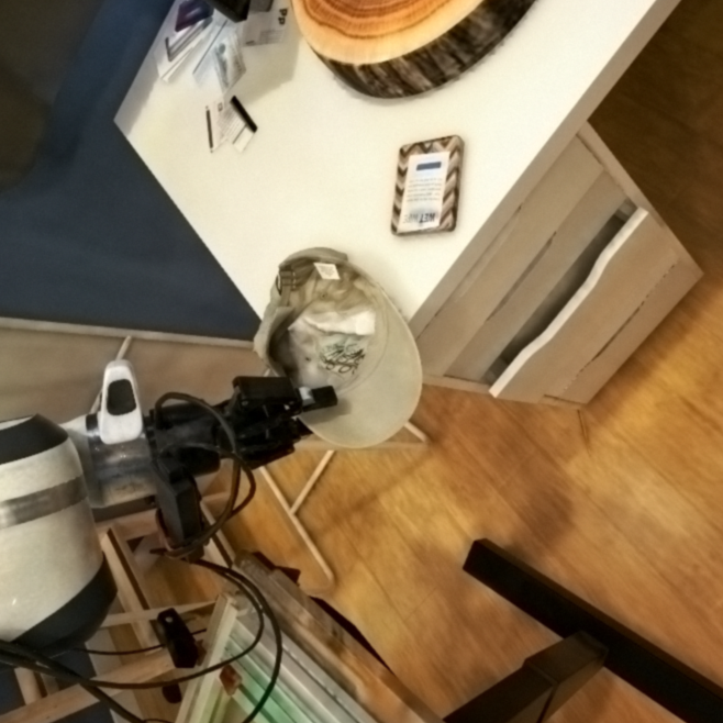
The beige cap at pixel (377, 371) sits 68.1 centimeters from the camera.
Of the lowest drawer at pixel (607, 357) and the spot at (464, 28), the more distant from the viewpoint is the lowest drawer at pixel (607, 357).
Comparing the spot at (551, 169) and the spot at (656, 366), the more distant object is the spot at (656, 366).
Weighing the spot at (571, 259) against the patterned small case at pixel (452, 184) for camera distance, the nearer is the patterned small case at pixel (452, 184).
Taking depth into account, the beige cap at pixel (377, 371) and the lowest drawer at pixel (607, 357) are 65.4 centimeters apart.
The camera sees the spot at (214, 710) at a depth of 77.9 centimeters.
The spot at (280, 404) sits 64.1 centimeters from the camera.
